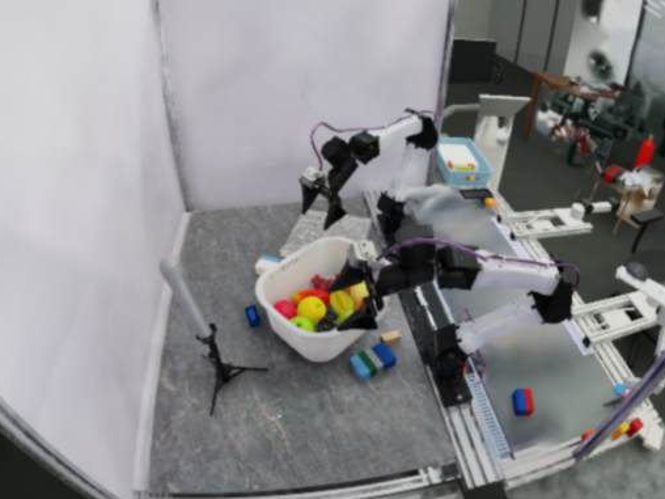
- Which of the two, the surface at (339, 207) or the black tripod at (225, 371), is further from the camera?
1) the surface at (339, 207) 2) the black tripod at (225, 371)
- 1) the surface at (339, 207)
- Which of the two, the grey microphone at (173, 270) or the surface at (33, 372), is further from the camera?
1) the grey microphone at (173, 270) 2) the surface at (33, 372)
- 1) the grey microphone at (173, 270)
- Which of the two, the surface at (156, 32) or the surface at (186, 195), is further from the camera?
1) the surface at (186, 195) 2) the surface at (156, 32)
- 1) the surface at (186, 195)
- Which of the two, the surface at (392, 436) or the surface at (7, 127), is further from the camera?
1) the surface at (7, 127) 2) the surface at (392, 436)
- 2) the surface at (392, 436)
- What's the straight distance from the black tripod at (225, 371) over to the grey microphone at (173, 270)?
1) 720 millimetres 2) 191 millimetres 3) 463 millimetres 4) 297 millimetres
- 4) 297 millimetres
- How far back from the lens is the surface at (62, 165)?
1) 210 millimetres 2) 660 millimetres 3) 372 millimetres
- 2) 660 millimetres
- Give an estimate of the distance between the surface at (7, 127) and the surface at (186, 195).
1) 1107 millimetres 2) 525 millimetres
- 1) 1107 millimetres
